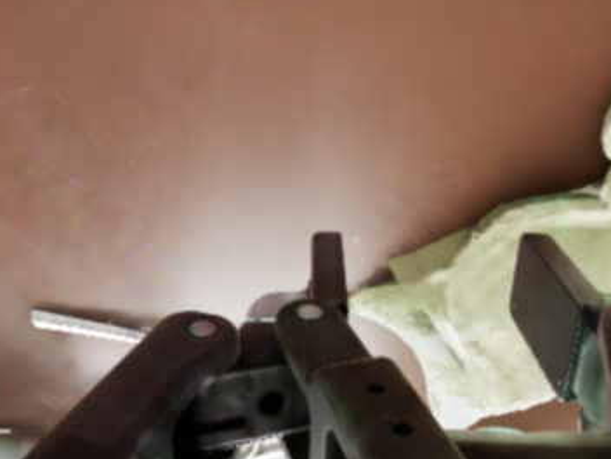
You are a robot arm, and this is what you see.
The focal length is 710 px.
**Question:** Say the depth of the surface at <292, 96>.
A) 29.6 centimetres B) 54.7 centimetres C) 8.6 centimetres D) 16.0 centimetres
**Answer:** A

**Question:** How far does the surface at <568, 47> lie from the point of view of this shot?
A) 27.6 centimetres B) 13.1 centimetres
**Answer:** A

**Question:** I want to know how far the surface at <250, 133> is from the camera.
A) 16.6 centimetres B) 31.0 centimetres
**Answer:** B

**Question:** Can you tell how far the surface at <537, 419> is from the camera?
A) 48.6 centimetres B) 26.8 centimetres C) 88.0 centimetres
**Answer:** A

